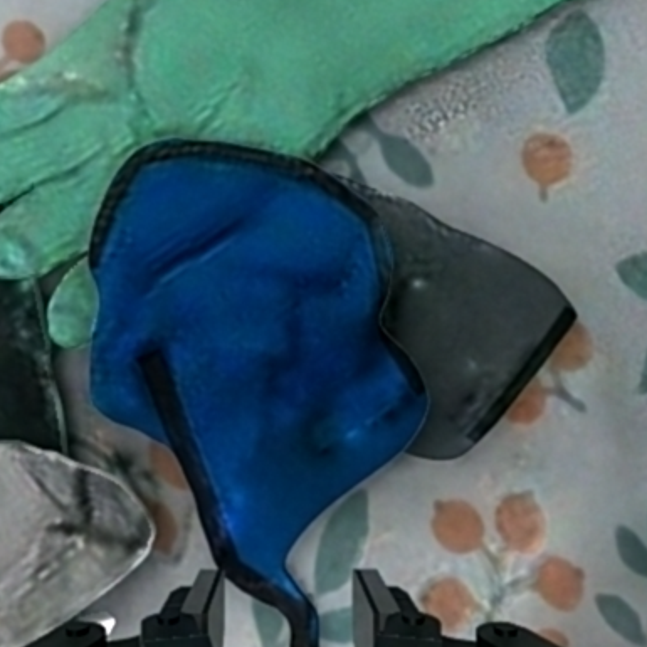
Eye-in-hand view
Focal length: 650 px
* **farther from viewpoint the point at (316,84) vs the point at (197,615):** the point at (316,84)
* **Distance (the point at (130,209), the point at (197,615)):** 161 millimeters
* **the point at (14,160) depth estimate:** 245 millimeters
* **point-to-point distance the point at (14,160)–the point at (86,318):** 68 millimeters
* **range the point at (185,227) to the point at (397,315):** 92 millimeters
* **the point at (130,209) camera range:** 250 millimeters
